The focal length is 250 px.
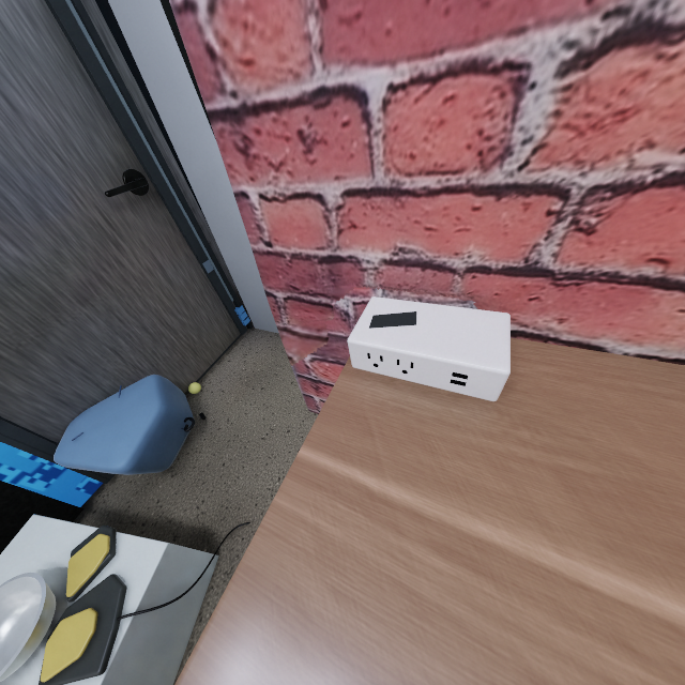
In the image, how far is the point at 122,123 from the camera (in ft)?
3.300

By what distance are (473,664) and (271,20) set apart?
42.2 centimetres

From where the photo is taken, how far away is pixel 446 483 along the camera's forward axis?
0.617ft

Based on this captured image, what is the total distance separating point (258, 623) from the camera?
152 mm

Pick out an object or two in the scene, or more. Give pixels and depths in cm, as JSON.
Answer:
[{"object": "white power outlet box", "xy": [408, 338], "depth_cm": 23.5}, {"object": "blue bag", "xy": [92, 440], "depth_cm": 93.7}]

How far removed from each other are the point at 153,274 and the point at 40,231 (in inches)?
14.67

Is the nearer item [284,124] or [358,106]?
[358,106]

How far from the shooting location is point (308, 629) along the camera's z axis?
0.481ft

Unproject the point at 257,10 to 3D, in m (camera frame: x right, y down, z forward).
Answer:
(-0.062, -0.244, 0.187)

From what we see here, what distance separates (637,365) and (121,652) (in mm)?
1122

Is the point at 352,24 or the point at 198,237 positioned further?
the point at 198,237

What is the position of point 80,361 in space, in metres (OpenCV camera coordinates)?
(-1.052, 0.075, 1.023)

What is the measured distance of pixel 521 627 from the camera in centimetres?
13.6

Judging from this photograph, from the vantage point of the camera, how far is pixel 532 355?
0.255 m

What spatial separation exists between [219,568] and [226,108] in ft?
4.174

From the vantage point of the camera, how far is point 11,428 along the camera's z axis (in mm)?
871

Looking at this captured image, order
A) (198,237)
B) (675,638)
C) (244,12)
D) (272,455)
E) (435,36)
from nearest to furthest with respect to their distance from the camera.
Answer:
(675,638) < (435,36) < (244,12) < (272,455) < (198,237)

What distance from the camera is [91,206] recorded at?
3.194 feet
